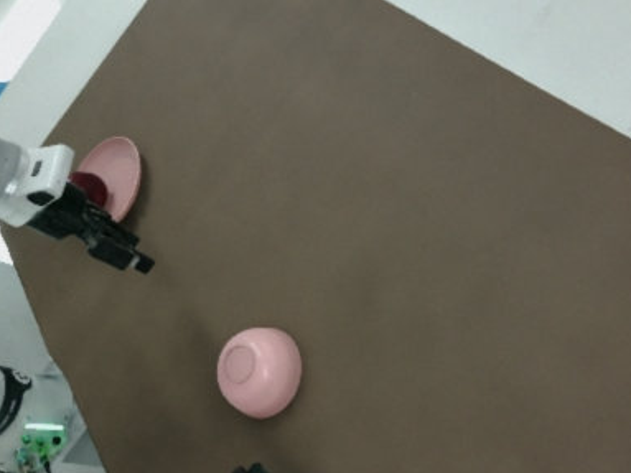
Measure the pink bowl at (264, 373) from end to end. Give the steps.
Physical span: about 11.4 cm
Edges: (259, 328), (259, 418)
Span in the image = 418 - 328 = 90 px
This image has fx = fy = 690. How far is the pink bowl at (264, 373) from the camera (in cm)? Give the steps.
Distance = focal length * physical span / span in the image = 690 * 11.4 / 90 = 87.4 cm
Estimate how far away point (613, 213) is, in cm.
70.0
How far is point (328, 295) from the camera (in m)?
0.889
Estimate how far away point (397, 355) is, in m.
0.800
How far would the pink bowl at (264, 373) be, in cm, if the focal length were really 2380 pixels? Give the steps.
Distance = focal length * physical span / span in the image = 2380 * 11.4 / 90 = 301.5 cm
